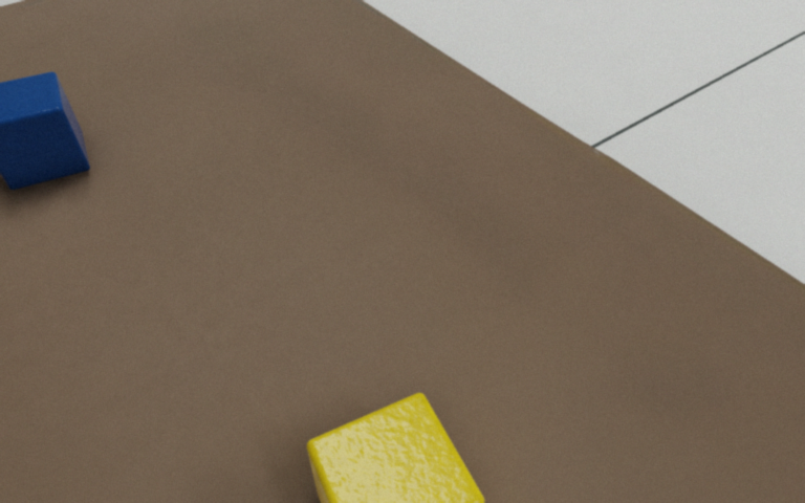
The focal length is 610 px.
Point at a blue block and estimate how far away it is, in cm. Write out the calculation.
Position in the image: (34, 136)
Endpoints: (24, 77), (47, 181)
Apparent span = sqrt((47 - 24)^2 + (181 - 77)^2) = 107 px
Real span ≈ 6.6 cm
Distance from the camera = focal length * real span / apparent span = 610 * 6.6 / 107 = 37.6 cm
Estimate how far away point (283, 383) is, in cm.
29.7
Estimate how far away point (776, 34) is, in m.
0.544
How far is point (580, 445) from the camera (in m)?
0.276
